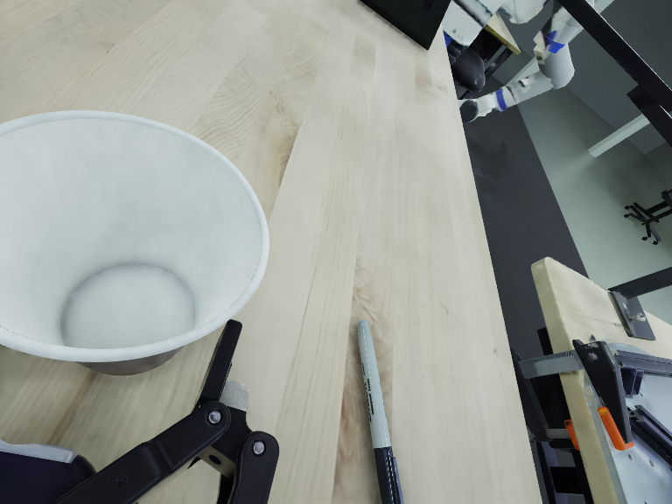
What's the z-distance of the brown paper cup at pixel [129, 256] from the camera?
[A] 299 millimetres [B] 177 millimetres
B
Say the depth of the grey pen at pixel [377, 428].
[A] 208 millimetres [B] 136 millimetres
A
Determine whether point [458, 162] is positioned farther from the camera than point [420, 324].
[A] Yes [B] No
A
